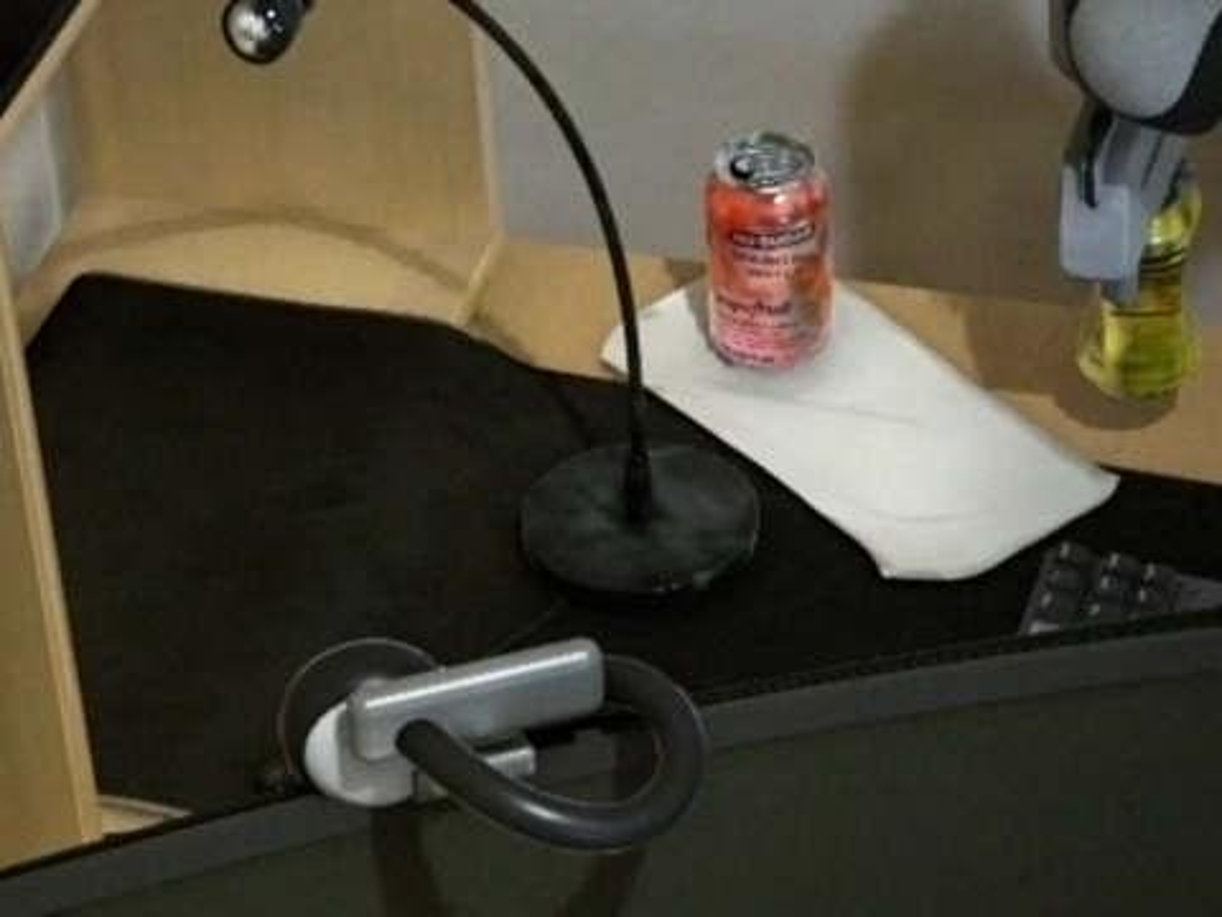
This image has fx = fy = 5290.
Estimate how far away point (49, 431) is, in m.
2.792
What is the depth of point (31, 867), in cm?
173.6
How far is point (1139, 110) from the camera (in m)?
2.417
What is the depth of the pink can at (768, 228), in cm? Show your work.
Physical size: about 12.7 cm
Edges: (763, 132), (776, 371)
Apparent size = sqrt((776 - 763)^2 + (371 - 132)^2) = 239 px
Distance from the camera = focal length * physical size / apparent size = 5290 * 12.7 / 239 = 281.1 cm
